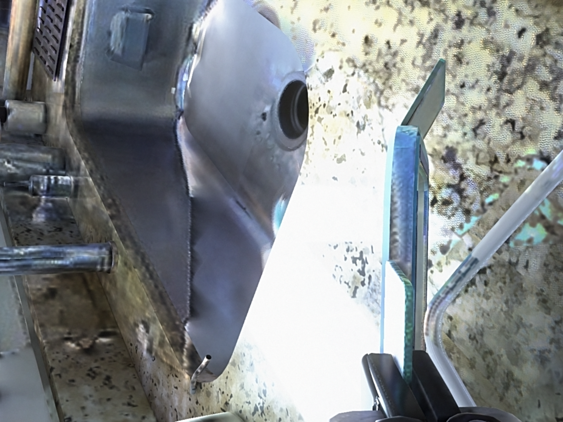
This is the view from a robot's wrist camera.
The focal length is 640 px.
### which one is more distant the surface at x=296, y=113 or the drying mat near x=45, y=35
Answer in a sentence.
That's the drying mat near x=45, y=35.

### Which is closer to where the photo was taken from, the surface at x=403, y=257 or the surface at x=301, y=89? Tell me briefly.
Should be the surface at x=403, y=257.

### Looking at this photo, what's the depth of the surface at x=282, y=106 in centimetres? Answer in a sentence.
The camera is 99.4 cm from the surface at x=282, y=106.

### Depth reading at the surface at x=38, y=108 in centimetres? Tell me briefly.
Roughly 126.2 cm.

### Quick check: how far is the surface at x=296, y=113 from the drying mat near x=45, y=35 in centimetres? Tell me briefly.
roughly 61.9 cm

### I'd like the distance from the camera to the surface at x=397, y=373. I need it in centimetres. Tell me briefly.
Approximately 14.9 cm.

